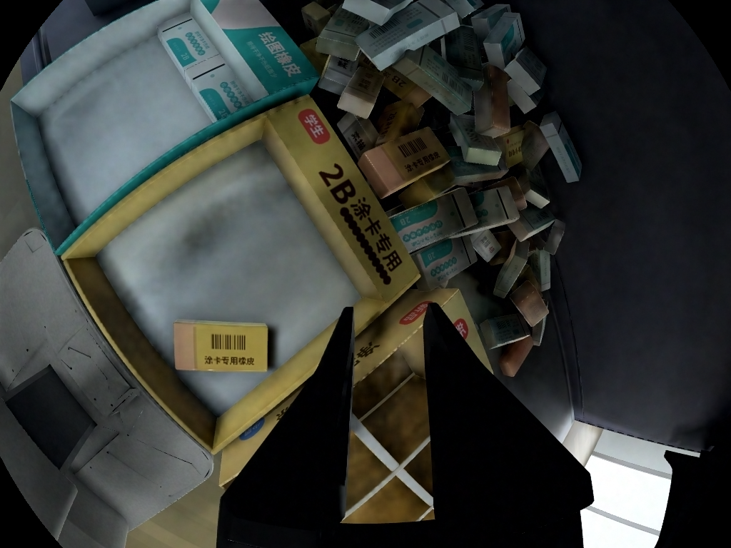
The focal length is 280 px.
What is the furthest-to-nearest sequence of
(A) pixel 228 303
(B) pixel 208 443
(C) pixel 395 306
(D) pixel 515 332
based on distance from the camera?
1. (D) pixel 515 332
2. (C) pixel 395 306
3. (A) pixel 228 303
4. (B) pixel 208 443

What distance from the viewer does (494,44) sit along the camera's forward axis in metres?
0.123

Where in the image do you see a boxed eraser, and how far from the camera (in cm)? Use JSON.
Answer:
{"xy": [174, 34], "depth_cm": 10.1}

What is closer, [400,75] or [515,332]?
[400,75]

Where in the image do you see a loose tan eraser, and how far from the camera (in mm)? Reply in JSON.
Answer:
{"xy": [491, 108], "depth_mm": 146}

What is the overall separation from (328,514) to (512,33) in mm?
251

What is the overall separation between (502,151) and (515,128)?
0.035 metres

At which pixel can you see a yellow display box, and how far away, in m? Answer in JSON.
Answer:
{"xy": [303, 200], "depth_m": 0.154}

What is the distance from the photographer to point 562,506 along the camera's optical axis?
0.028 metres

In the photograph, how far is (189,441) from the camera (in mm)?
322

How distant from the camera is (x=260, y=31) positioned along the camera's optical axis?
111 millimetres

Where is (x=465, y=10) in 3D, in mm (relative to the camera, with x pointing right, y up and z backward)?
(61, 162, -111)

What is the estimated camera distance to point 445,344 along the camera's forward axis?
0.246ft

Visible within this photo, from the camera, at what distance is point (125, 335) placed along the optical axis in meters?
0.101

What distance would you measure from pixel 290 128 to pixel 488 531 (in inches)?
6.68

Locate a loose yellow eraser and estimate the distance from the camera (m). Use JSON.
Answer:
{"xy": [230, 343], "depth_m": 0.133}

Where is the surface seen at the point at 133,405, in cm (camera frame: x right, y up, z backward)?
(-34.5, -19.5, -28.4)

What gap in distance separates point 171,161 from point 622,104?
0.298m

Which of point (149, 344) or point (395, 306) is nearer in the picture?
point (149, 344)

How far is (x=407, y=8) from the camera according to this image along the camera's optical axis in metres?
0.104

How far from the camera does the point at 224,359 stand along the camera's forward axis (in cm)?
13.1
